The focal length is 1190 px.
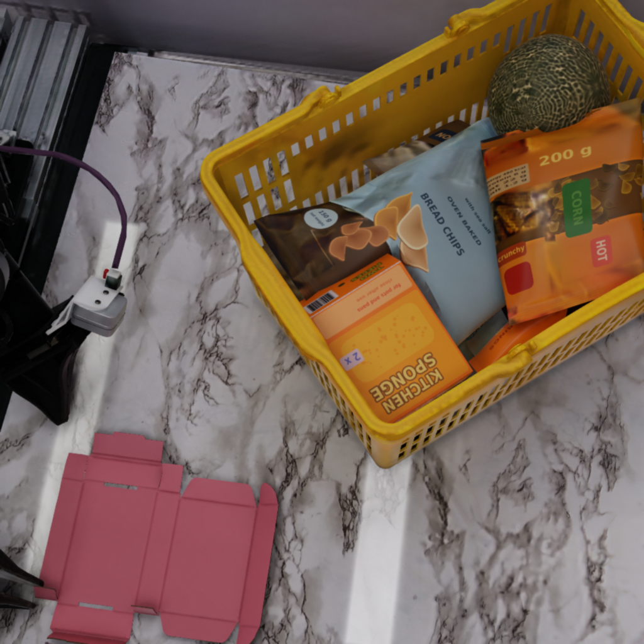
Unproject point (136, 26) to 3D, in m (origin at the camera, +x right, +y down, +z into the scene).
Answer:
(-0.226, -0.360, 1.447)

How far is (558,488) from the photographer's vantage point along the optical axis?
3.987 ft

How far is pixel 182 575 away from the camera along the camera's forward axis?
118.2 centimetres

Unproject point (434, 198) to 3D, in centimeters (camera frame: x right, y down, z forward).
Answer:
(10.7, -11.8, 113.3)

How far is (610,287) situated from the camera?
1.10 metres

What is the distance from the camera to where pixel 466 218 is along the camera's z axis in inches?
45.15

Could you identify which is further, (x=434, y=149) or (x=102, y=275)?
(x=102, y=275)

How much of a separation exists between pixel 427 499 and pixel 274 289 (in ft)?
1.02

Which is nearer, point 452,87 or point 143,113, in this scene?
point 452,87

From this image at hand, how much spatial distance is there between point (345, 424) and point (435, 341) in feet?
0.70

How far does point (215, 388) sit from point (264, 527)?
161 mm

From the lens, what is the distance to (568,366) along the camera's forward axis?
1267 mm

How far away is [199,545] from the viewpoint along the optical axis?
3.915ft

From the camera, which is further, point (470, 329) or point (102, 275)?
point (102, 275)

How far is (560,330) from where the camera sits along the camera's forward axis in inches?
40.39

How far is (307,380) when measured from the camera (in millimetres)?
1263

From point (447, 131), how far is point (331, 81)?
0.25 meters
